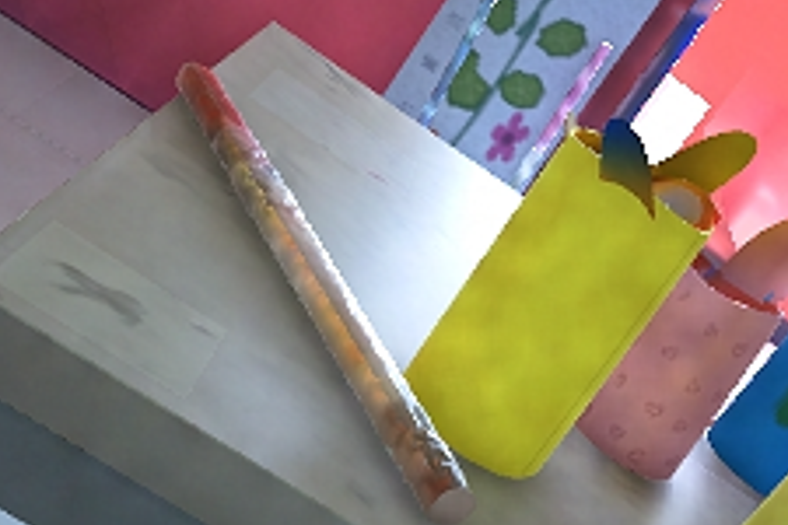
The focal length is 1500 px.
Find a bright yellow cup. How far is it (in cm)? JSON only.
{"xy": [548, 299], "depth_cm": 55.4}
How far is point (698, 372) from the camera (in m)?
0.68
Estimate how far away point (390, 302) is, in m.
0.68
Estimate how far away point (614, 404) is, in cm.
68.6
